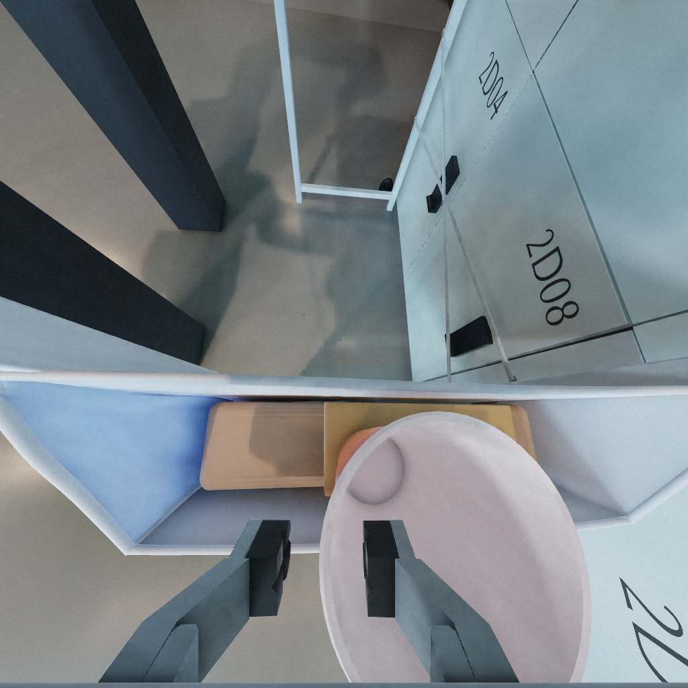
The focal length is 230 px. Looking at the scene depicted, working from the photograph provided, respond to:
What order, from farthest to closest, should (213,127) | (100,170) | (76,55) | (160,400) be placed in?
(213,127) → (100,170) → (76,55) → (160,400)

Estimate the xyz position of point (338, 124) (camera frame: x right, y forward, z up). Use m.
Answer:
(-0.026, 1.026, 0.998)

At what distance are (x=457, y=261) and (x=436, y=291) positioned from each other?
10.0 centimetres

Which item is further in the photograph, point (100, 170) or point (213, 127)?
point (213, 127)

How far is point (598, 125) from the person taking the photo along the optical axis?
24.0 centimetres

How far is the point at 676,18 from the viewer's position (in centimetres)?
18.7

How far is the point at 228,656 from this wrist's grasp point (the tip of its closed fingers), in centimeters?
80.3

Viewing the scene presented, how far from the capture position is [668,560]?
0.615ft

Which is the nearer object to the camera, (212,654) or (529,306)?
(212,654)

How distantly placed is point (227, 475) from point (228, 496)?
0.042m

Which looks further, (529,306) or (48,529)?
(48,529)

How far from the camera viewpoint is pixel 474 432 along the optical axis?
95 mm

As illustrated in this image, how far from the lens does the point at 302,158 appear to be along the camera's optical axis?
0.947 metres

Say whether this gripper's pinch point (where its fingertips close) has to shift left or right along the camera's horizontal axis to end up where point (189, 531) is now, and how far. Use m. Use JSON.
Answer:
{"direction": "left", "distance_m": 0.108}

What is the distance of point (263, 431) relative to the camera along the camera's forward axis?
0.211 m

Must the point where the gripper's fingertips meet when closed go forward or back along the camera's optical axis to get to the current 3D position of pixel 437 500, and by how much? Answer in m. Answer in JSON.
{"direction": "forward", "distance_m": 0.060}

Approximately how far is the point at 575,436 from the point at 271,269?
2.698 ft

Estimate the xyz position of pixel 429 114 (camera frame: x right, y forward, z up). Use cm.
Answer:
(23.9, 63.0, 64.1)

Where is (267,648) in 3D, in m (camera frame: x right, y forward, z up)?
(-0.176, 0.520, -0.701)

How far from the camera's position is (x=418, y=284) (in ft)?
2.217

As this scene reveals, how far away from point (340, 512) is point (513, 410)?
210mm

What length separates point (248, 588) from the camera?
0.067m

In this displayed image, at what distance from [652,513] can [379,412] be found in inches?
9.93

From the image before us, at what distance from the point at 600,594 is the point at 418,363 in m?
0.476

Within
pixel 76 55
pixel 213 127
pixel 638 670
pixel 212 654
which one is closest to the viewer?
pixel 212 654

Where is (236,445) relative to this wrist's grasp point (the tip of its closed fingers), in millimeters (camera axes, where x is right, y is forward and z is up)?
(-92, 119, -19)

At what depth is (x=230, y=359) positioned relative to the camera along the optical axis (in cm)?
69.0
